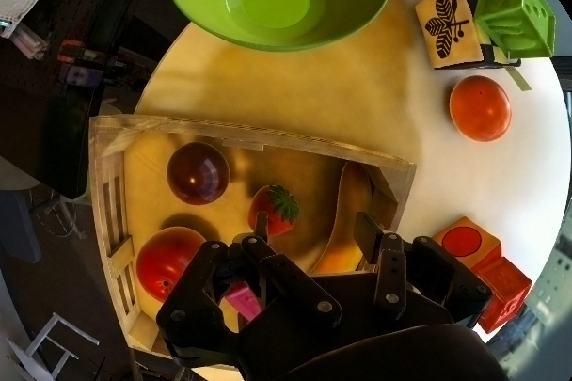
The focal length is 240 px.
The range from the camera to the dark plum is 179 millimetres.
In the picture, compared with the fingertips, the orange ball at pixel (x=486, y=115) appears higher.
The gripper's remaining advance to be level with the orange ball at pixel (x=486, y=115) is 7 millimetres.
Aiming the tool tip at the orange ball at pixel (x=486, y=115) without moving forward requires 167 millimetres to the right and 96 millimetres up.
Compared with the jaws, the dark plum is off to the left.
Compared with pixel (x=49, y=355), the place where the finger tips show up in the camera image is higher.
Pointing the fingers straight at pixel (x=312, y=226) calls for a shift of 15 millimetres to the right and 36 millimetres down.
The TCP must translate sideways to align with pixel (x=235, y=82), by 61 millimetres to the left.
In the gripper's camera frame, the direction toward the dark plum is up.
